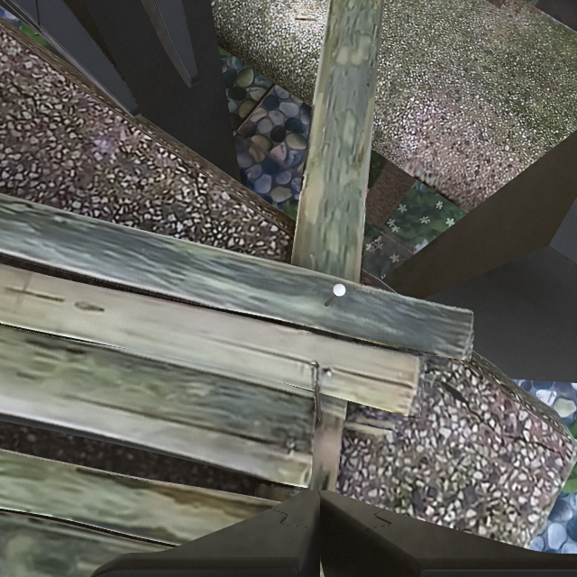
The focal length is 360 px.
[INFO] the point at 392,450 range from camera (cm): 17.6
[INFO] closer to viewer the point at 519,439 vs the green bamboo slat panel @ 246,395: green bamboo slat panel @ 246,395
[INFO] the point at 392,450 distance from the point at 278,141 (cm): 81.3
